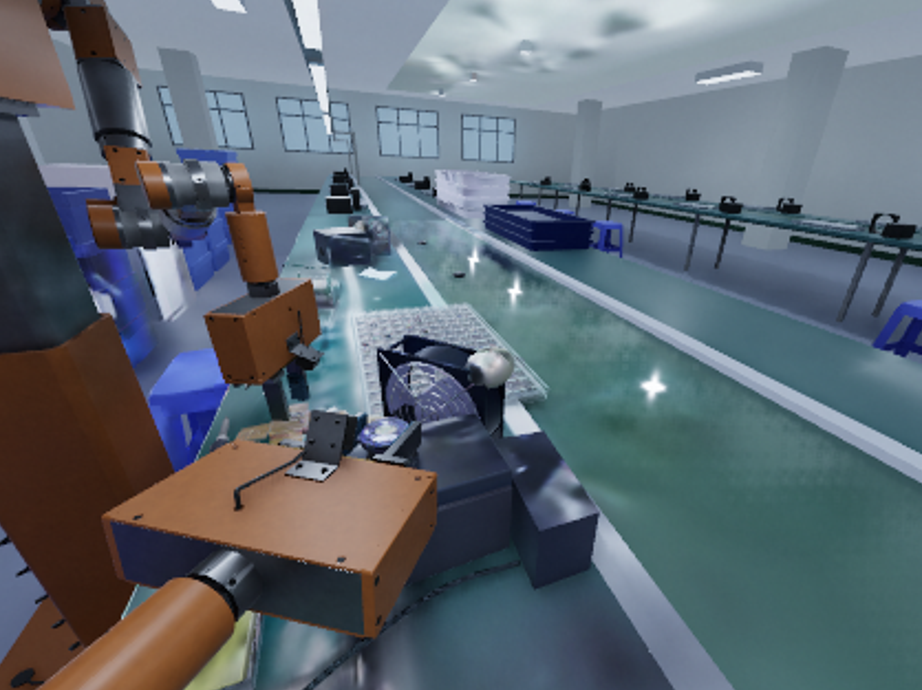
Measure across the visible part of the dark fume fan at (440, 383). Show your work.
Real size ~ 16.0 cm
Edge pixels: (379, 374), (504, 393)
Apparent size = sqrt((504 - 379)**2 + (393 - 374)**2) = 126 px
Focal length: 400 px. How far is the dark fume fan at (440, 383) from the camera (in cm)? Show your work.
Distance from the camera = focal length * real size / apparent size = 400 * 16.0 / 126 = 50.8 cm
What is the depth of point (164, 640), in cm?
16.4
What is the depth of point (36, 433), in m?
0.493
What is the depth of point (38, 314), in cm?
46.1
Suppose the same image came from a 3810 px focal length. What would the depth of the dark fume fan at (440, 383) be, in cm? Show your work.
Distance from the camera = focal length * real size / apparent size = 3810 * 16.0 / 126 = 483.8 cm
